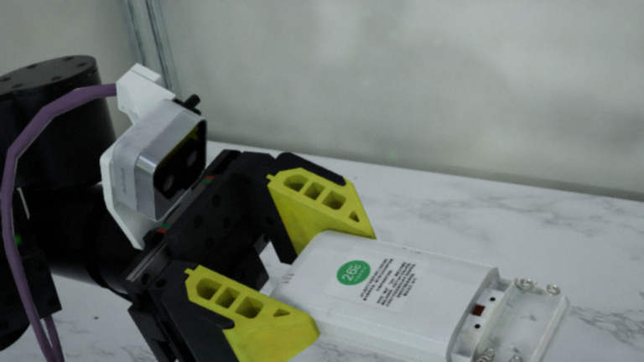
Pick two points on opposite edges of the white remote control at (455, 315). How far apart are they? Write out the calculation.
Actual size: about 12.8 cm
Endpoints: (283, 276), (557, 338)
Size in the image = sqrt((557 - 283)^2 + (338 - 276)^2) = 281 px
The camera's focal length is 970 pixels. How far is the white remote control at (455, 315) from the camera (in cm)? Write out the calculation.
Distance from the camera = focal length * actual size / size in the image = 970 * 12.8 / 281 = 44.2 cm
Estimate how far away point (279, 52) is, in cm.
100.3
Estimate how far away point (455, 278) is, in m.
0.425
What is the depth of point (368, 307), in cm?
42.6
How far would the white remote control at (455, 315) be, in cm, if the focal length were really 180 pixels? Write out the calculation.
Distance from the camera = focal length * actual size / size in the image = 180 * 12.8 / 281 = 8.2 cm
